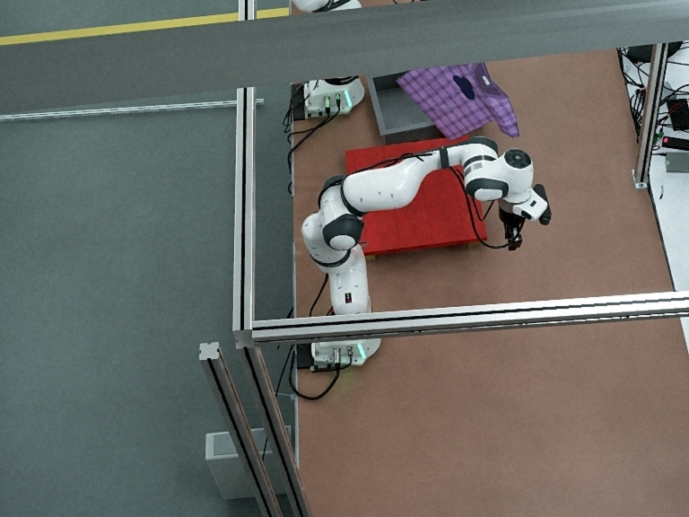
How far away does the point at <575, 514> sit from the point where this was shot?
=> 3.36 metres
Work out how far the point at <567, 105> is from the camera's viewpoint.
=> 4.24 metres
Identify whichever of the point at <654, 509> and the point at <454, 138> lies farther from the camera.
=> the point at <454, 138>
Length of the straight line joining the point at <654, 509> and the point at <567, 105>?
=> 1.54 metres
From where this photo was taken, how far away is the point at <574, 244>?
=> 3.89 metres
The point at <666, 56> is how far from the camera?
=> 3.50 metres
